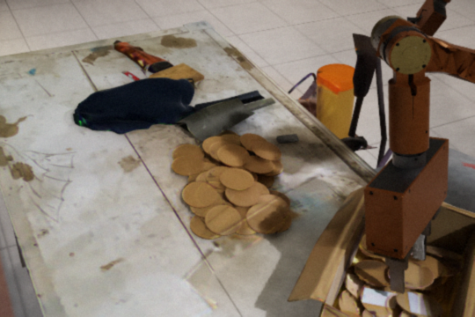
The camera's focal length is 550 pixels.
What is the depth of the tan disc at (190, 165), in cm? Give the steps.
Real size ≈ 5.5 cm
Endpoints: (171, 165), (203, 165)
Apparent size = 203 − 171 = 32 px
Distance from the camera = focal length × real size ÷ apparent size = 550 × 5.5 ÷ 32 = 94.5 cm
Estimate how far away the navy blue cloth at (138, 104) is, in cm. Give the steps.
Real size ≈ 24.9 cm
Endpoints: (73, 117), (193, 95)
Apparent size = √((193 − 73)² + (117 − 95)²) = 122 px
Distance from the camera = focal length × real size ÷ apparent size = 550 × 24.9 ÷ 122 = 112.3 cm
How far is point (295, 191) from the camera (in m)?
0.920
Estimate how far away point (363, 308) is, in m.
0.723
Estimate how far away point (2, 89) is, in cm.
113.1
